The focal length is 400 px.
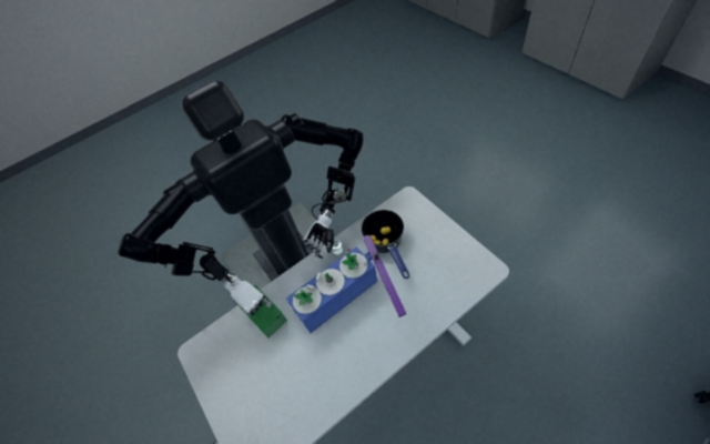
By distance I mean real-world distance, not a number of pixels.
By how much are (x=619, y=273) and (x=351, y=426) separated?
66.45 inches

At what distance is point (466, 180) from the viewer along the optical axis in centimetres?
275.0

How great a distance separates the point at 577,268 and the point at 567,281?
0.111 metres

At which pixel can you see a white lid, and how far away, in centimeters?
[338,276], 146.5 centimeters

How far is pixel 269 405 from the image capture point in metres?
1.368

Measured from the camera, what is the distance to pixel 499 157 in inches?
111.42

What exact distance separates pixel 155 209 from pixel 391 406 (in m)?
1.452

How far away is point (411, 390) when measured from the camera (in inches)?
79.88

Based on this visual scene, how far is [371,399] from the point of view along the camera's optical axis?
2030 mm

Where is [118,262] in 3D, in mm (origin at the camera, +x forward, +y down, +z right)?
(2735, 278, -1625)

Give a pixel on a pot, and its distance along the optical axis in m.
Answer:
(384,218), 1.711 m

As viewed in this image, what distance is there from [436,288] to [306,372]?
57.3 centimetres

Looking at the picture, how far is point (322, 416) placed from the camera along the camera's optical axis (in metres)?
1.326

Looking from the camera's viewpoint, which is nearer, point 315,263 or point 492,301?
point 315,263

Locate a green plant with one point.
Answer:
(312,301)

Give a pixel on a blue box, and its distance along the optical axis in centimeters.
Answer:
(357, 289), 150.8 centimeters

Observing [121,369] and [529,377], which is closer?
[529,377]

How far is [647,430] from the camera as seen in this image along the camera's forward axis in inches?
71.04

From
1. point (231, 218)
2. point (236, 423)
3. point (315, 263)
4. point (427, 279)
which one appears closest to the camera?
point (236, 423)

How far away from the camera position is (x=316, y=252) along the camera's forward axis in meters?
1.573

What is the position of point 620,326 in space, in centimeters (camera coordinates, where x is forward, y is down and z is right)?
(207.2, 54.5, 138.1)
